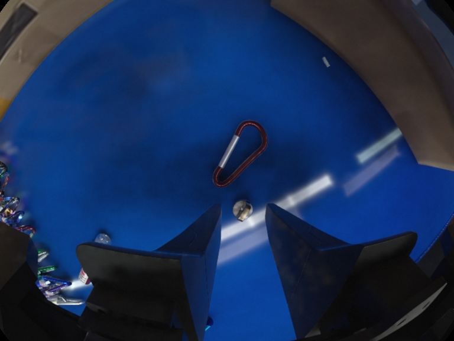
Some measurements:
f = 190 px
> Sighting down the gripper, is the dark red carabiner clip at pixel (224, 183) within 3 cm of that line? Return a boolean.
true
> Which direction and how far sideways to align the fingertips with the spot at pixel (407, 136)?
right: 14.3 cm
> In the end effector's frame, what displacement reaches the spot at pixel (327, 68)?
right: 6.2 cm, up: 9.1 cm, forward: 3.0 cm
> How far left/right must the TCP travel to sit in line with the spot at pixel (431, 193)?
right: 22.3 cm
> How much reach is still needed along the approach axis to get level with the dark red carabiner clip?
1.0 cm
> How far in the gripper's pointing direction does the spot at pixel (431, 193) lie beyond the fingertips?
1.1 cm
> Tell me the up/down offset of the spot at pixel (407, 136) relative to the end effector's line of sight in the wrist image.
up: 5.0 cm
> How far does the arm still need to advance before the fingertips are even with the spot at pixel (407, 136)?
1.4 cm
